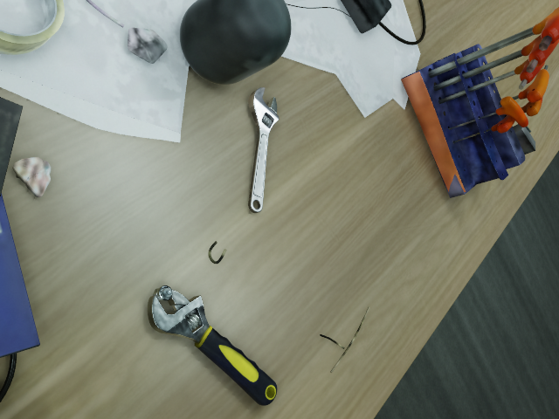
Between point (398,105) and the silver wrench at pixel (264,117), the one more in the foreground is the silver wrench at pixel (264,117).
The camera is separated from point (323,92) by 87.3 centimeters.
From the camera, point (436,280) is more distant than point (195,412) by 31.3 centimeters.
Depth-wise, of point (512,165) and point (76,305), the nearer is point (76,305).
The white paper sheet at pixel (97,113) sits 63.4 centimeters from the camera.
